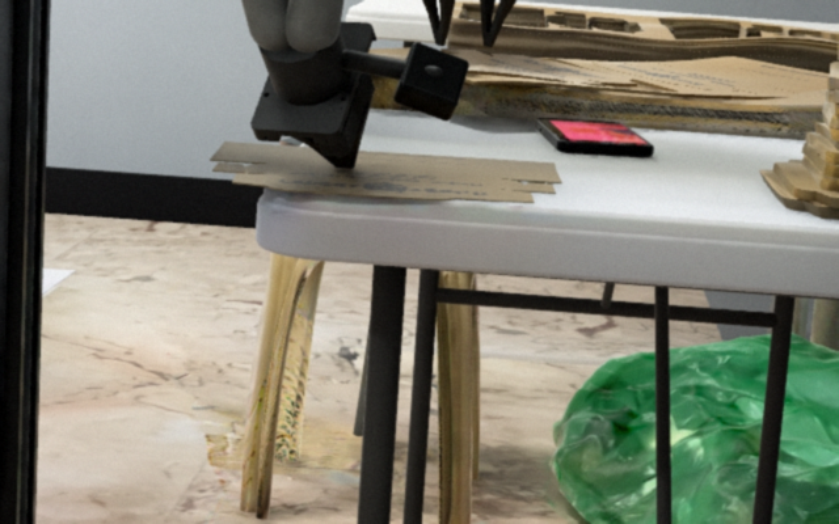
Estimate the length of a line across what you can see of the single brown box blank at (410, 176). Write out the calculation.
Actual span ≈ 24.5 cm
Edge pixels: (217, 164), (553, 185)
Apparent span = sqrt((553 - 217)^2 + (185 - 164)^2) = 337 px
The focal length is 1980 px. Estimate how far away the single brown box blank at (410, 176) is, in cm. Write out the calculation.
Depth = focal length * actual span / apparent span = 1980 * 24.5 / 337 = 143.9 cm
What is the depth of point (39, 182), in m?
1.882
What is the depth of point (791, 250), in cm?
133.9
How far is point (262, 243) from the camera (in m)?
1.375
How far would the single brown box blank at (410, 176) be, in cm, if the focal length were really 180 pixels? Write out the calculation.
Depth = focal length * actual span / apparent span = 180 * 24.5 / 337 = 13.1 cm
